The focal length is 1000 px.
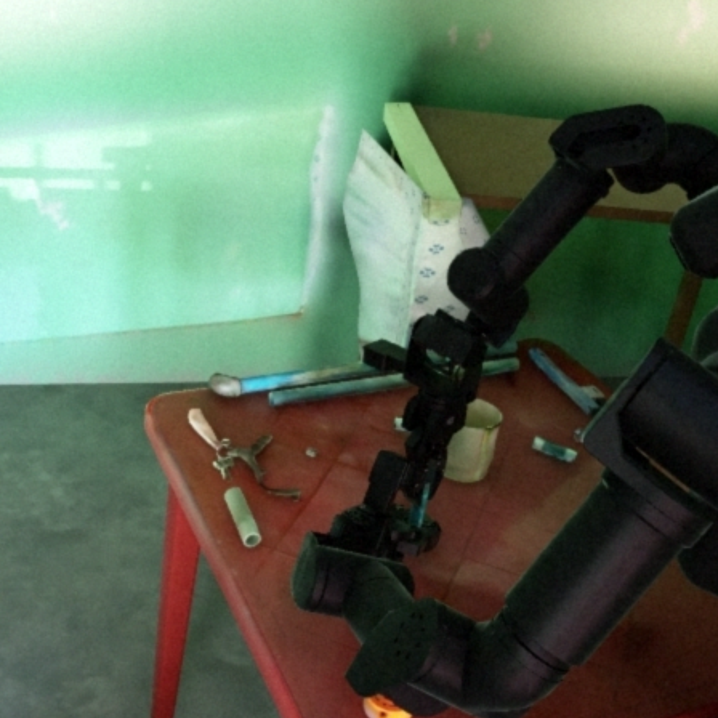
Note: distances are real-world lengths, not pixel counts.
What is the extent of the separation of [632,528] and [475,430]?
75.5cm

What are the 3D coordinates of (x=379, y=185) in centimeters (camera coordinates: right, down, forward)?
(4.6, -39.7, 226.9)

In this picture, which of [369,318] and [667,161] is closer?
[667,161]

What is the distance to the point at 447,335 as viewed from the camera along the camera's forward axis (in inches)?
51.11

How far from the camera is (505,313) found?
1.321m

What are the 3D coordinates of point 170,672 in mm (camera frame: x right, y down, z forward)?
(-363, 603, 1942)

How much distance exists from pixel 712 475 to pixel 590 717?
54.9 centimetres

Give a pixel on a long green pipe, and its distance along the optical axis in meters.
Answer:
(351,387), 1.778 meters

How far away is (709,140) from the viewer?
3.978ft

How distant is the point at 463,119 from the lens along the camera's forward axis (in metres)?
2.432

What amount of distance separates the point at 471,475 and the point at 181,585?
0.595m

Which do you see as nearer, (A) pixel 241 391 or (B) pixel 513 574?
(B) pixel 513 574

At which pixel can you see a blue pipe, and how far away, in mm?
[237, 387], 1717 mm

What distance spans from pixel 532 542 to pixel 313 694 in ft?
1.498

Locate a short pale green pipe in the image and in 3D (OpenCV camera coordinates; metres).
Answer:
(249, 524), at (-0.153, 0.231, 1.403)

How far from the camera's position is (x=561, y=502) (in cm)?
160.0

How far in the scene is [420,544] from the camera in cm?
135.7

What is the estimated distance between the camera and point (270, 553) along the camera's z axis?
54.93 inches

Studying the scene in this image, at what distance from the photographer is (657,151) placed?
1.197 m

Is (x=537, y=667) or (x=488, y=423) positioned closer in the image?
(x=537, y=667)
